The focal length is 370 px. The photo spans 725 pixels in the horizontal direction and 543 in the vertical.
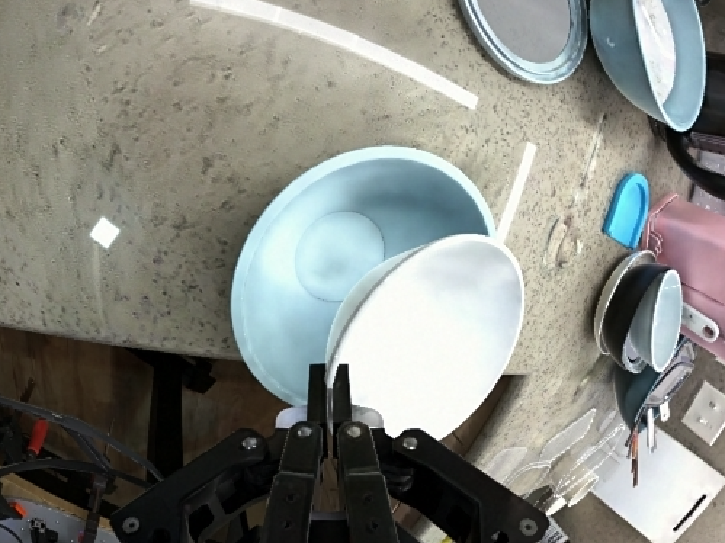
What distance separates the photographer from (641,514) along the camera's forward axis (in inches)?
24.77

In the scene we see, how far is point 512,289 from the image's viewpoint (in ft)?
0.644

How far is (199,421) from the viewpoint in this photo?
1.290 meters

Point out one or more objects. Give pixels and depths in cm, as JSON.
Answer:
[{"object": "round lid", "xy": [531, 3], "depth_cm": 27.3}, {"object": "plate", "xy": [602, 307], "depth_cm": 45.4}, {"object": "blue bowl", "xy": [619, 55], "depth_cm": 26.2}, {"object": "clear container", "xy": [599, 436], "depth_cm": 58.2}]

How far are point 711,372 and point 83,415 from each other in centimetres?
201.2

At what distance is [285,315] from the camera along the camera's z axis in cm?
27.2

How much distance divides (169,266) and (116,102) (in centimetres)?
12.5

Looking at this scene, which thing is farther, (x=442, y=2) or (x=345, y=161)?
(x=442, y=2)

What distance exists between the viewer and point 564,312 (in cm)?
46.0

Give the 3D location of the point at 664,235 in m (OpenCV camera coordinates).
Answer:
(0.484, -0.064, 0.462)

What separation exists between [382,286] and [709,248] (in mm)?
566

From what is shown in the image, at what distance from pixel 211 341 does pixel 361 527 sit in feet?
0.778

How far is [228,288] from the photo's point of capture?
10.71 inches

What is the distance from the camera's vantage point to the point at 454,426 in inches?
8.24

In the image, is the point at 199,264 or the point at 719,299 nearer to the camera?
the point at 199,264

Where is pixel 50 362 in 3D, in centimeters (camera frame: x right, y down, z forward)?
(-109.4, 30.6, 96.1)

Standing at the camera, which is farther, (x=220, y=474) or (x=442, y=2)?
(x=442, y=2)

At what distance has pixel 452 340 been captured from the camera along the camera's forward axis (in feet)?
0.750
